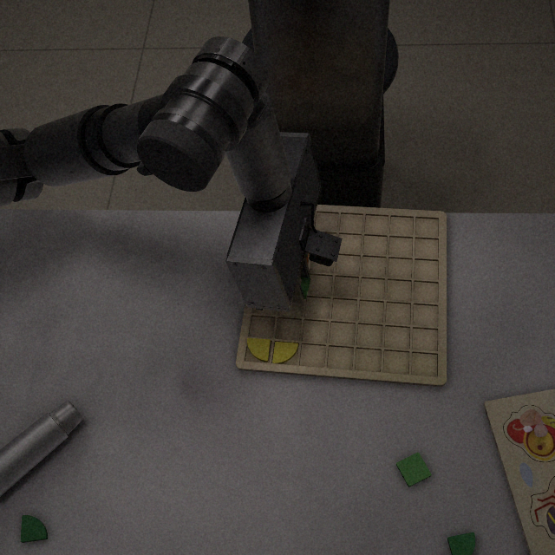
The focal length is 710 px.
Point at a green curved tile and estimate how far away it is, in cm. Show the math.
Pixel: (28, 533)
Edges: (20, 528), (46, 528)
Apparent size = 46 - 20 = 26 px
Physical size: about 2.6 cm
Depth = focal length * physical size / apparent size = 710 * 2.6 / 26 = 71.0 cm
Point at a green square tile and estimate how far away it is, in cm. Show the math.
Pixel: (416, 471)
Edges: (407, 457), (419, 482)
Apparent size = sqrt((419 - 407)^2 + (482 - 457)^2) = 28 px
Physical size: about 2.6 cm
Depth = focal length * physical size / apparent size = 710 * 2.6 / 28 = 65.9 cm
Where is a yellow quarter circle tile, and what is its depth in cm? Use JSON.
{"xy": [262, 355], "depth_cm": 76.7}
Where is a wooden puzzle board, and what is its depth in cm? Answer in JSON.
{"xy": [531, 477], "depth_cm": 68.4}
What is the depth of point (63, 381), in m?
0.777
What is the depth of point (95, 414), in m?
0.755
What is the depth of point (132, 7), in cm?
222.0
